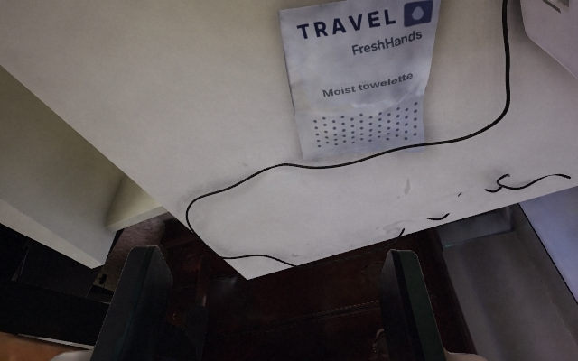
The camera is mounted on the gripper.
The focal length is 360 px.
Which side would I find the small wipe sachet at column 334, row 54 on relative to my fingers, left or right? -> Right.
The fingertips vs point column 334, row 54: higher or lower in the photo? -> Lower.
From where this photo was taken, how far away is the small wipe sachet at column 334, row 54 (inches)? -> ~5.6 inches.
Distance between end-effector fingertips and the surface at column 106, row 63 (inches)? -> ~4.2 inches.
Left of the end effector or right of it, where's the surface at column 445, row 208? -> Right.
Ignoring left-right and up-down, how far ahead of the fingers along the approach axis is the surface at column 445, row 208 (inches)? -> ~3.1 inches.
